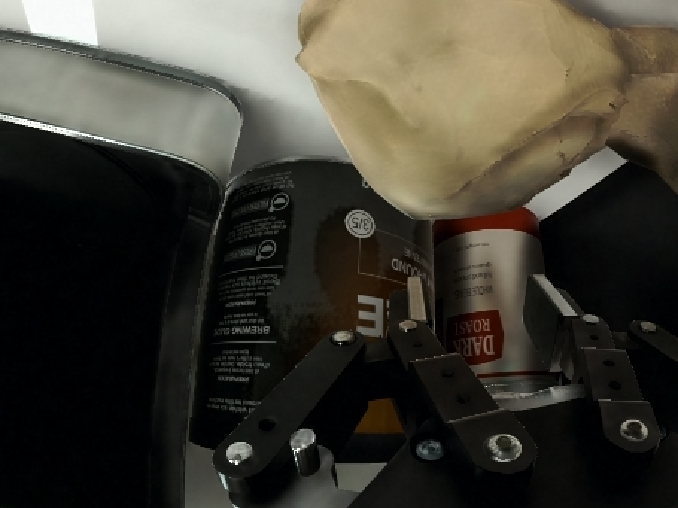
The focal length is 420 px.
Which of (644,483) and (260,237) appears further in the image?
(260,237)

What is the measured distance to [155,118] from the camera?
16.8cm

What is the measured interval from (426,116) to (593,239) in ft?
0.665

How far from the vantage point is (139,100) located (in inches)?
6.56

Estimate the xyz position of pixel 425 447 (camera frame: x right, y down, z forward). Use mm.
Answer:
(16, 38, 74)

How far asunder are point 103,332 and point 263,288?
0.461 feet

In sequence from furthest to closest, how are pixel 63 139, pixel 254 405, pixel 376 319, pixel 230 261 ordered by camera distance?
pixel 230 261 → pixel 376 319 → pixel 254 405 → pixel 63 139

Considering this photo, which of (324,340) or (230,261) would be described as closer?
(324,340)

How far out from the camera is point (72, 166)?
0.180 metres

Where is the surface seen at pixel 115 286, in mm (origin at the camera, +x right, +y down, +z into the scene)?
(-163, 24, 277)

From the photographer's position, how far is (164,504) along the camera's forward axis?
0.167 meters

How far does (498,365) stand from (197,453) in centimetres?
27.4

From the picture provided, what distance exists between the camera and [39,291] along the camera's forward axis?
0.257 metres

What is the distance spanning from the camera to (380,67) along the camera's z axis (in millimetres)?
121

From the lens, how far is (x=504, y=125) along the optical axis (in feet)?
0.408

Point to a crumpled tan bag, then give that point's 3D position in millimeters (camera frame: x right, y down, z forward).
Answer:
(382,42), at (12, -63, 115)

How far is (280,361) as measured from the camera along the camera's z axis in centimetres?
20.0

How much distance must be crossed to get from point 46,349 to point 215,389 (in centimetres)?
15.0
